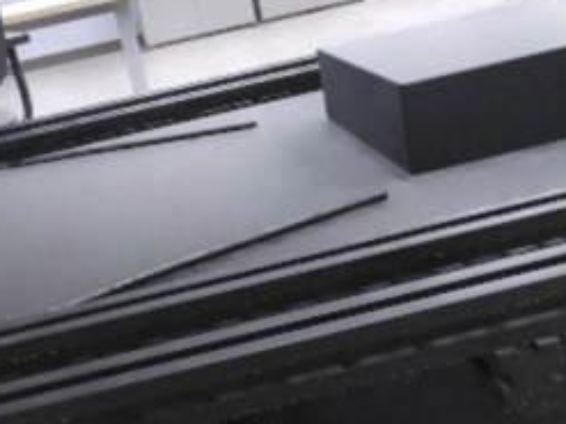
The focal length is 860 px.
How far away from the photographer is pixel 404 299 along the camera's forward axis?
413 mm

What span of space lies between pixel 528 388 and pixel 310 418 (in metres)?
0.268

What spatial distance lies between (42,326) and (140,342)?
5.4 cm

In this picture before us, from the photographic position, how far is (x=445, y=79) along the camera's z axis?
2.047 ft

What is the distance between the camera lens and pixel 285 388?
0.391 m

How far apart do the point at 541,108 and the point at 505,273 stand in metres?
0.262

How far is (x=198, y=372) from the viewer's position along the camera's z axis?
1.243ft

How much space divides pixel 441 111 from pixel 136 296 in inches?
11.08

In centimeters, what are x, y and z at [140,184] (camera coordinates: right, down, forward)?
(-12.5, -2.4, 75.1)

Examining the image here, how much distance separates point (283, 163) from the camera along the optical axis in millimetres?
733

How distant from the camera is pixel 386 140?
0.681 m

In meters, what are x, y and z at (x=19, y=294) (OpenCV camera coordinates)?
(-0.174, 0.055, 0.556)

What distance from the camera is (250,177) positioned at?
0.712 m

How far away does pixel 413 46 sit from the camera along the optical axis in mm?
742

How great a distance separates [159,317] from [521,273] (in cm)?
17.9

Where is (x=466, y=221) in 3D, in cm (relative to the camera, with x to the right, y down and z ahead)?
(10.0, 0.5, 49.0)

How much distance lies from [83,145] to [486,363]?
2.022 feet

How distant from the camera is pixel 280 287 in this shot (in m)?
0.455
